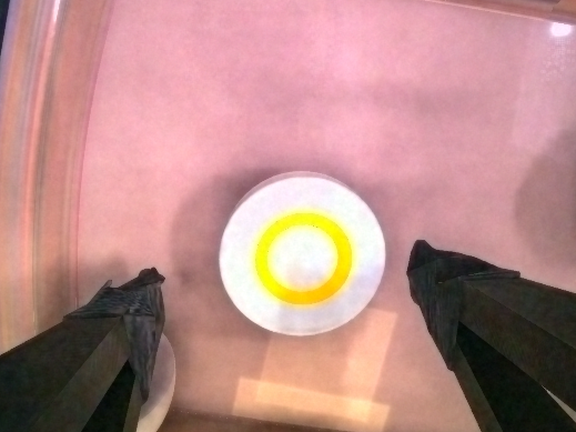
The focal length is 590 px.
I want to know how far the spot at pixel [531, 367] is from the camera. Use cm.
9.7
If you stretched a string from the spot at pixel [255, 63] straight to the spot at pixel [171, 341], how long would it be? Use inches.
3.2
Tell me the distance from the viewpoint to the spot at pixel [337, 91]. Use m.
0.152
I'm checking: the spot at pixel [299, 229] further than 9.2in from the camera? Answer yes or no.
No.
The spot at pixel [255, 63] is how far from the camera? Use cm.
14.9
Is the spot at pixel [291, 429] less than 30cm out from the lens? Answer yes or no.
Yes.
